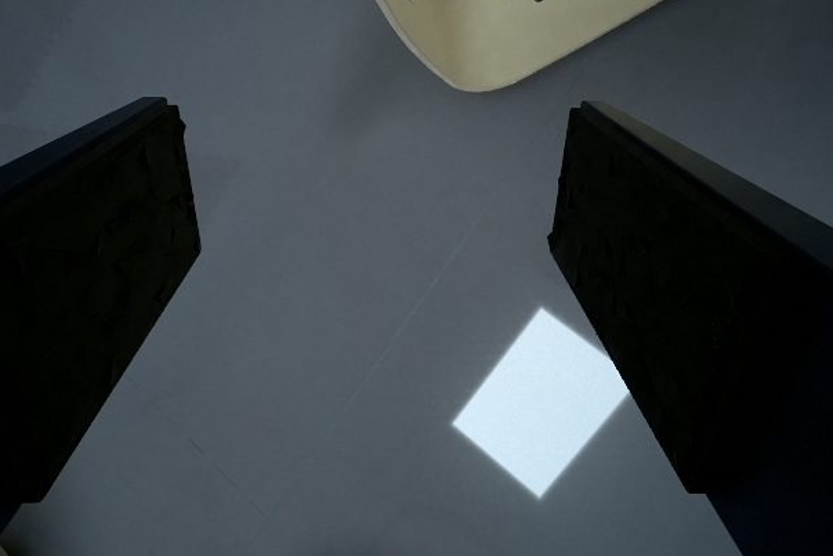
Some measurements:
After going 29 centimetres forward, am I still short of the small cream basket at (498, 31)? True or false? false
Along the approach direction, how far is the spot at (825, 144) past the fingertips? 15.7 centimetres
How far does the TCP still need to travel forward to reach the level of the spot at (350, 486)? 15.7 centimetres
Where is the small cream basket at (498, 31) left-right relative to the gripper fingers, and how far? 6.2 centimetres right
